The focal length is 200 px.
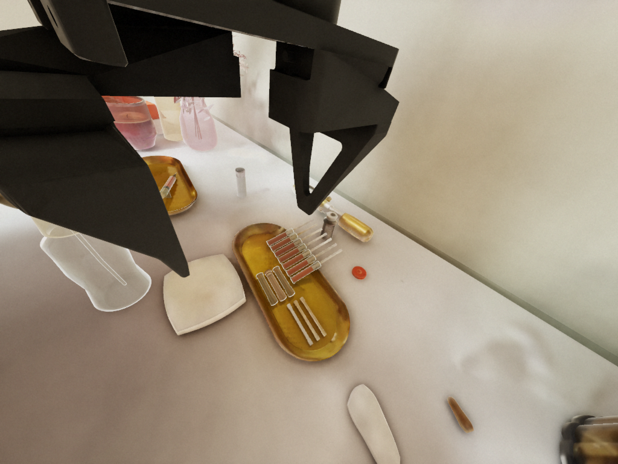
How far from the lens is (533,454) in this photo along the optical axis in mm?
173

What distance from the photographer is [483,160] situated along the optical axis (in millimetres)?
274

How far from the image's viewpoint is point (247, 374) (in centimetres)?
18.3

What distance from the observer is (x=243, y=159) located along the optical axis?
1.663 ft

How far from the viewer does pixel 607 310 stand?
0.250 meters

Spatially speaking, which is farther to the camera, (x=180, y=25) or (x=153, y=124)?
(x=153, y=124)

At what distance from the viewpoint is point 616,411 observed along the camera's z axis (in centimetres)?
20.9

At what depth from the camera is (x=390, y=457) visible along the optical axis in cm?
15.3

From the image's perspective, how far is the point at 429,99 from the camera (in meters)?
0.289

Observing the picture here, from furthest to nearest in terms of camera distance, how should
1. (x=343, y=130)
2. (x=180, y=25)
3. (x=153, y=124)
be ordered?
(x=153, y=124) → (x=343, y=130) → (x=180, y=25)

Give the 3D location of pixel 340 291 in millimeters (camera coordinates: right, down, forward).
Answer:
(42, 79, 264)

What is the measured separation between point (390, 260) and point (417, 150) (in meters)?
0.186

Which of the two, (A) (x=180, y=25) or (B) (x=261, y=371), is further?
(B) (x=261, y=371)

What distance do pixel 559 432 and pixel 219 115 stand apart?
0.972 meters

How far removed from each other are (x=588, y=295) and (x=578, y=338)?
7.3 centimetres

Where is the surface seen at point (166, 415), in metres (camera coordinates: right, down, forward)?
(-0.111, 0.143, 0.155)

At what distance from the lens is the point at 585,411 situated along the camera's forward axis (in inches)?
8.07

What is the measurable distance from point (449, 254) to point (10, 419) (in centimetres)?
51.8

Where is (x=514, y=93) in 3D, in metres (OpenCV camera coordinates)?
(0.241, -0.162, 0.233)

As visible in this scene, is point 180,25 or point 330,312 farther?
point 330,312

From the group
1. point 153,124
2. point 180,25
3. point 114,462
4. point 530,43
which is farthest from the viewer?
point 153,124

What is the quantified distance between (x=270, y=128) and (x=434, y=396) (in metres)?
0.616

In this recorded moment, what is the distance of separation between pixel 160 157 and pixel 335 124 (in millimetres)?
494
